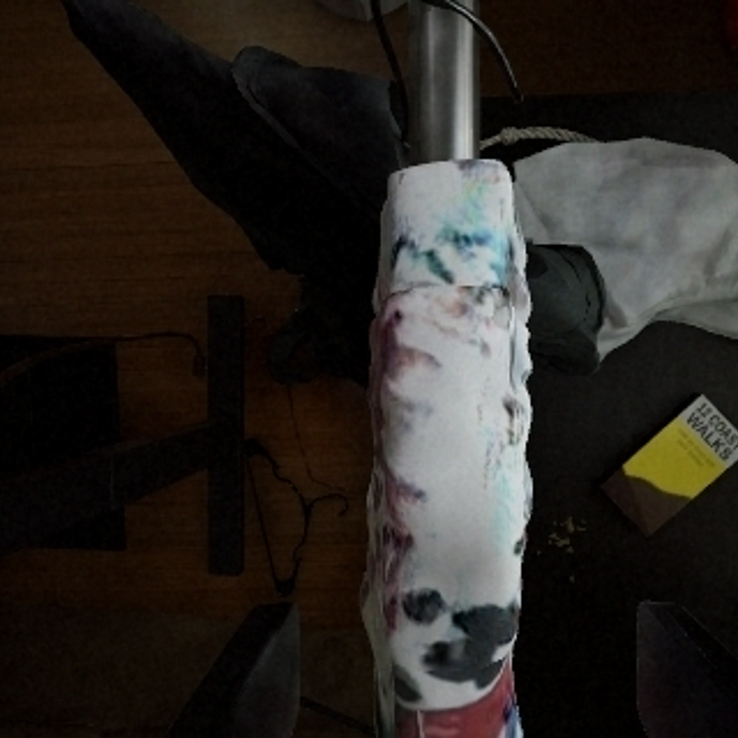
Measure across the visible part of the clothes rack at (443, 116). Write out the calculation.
True size ≈ 4.0 cm
Edges: (443, 9), (443, 160)
Apparent size = 160 − 9 = 151 px
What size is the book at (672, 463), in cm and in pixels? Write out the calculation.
True size ≈ 17.2 cm
Edges: (622, 509), (724, 417)
Apparent size = √((724 − 622)² + (509 − 417)²) = 137 px
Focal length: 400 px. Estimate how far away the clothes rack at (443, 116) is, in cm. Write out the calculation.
Distance = focal length × true size / apparent size = 400 × 4.0 / 151 = 10.6 cm
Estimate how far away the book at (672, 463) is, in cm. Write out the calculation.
Distance = focal length × true size / apparent size = 400 × 17.2 / 137 = 50.2 cm
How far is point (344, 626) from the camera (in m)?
1.007
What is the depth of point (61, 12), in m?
0.976
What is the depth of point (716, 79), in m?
0.935
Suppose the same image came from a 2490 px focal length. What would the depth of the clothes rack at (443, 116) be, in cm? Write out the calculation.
Distance = focal length × true size / apparent size = 2490 × 4.0 / 151 = 66.0 cm
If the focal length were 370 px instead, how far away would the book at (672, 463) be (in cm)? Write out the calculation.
Distance = focal length × true size / apparent size = 370 × 17.2 / 137 = 46.5 cm
